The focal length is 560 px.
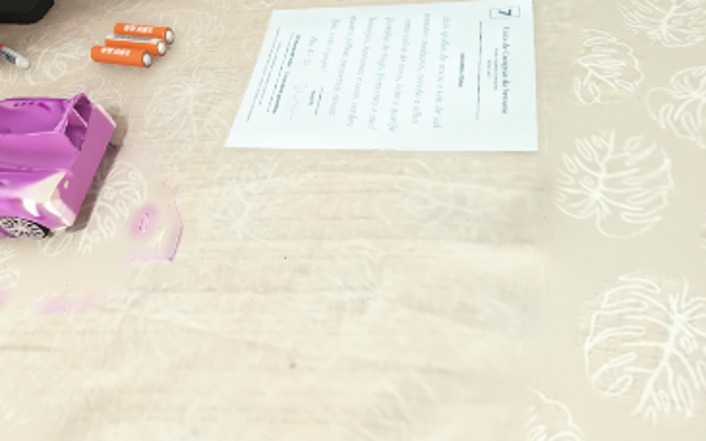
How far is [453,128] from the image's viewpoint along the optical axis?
37.6 cm

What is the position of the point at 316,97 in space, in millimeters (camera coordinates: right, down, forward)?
(-26, -90, 418)

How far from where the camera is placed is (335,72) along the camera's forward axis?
16.93 inches

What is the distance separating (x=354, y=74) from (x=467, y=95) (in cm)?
8.8

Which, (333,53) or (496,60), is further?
(333,53)

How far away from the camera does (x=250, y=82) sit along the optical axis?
441 millimetres

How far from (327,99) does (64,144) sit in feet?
0.57

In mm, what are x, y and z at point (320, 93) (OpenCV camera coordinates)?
(-23, -94, 420)

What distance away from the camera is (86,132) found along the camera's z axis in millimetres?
389

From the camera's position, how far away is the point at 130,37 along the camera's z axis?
1.568 feet

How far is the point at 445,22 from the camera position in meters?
0.44

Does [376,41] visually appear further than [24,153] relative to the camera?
Yes

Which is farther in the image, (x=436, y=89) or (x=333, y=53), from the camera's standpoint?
(x=333, y=53)

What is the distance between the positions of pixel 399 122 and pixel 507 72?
8.8 cm

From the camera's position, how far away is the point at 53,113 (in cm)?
39.4

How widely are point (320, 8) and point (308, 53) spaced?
0.178ft

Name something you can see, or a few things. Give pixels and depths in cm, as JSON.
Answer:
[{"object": "orange battery", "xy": [157, 49], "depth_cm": 47.1}, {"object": "black battery cover", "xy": [14, 2], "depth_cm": 55.0}, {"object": "white paper sheet", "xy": [449, 88], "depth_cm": 39.8}]

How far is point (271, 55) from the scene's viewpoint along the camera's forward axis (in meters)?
0.46
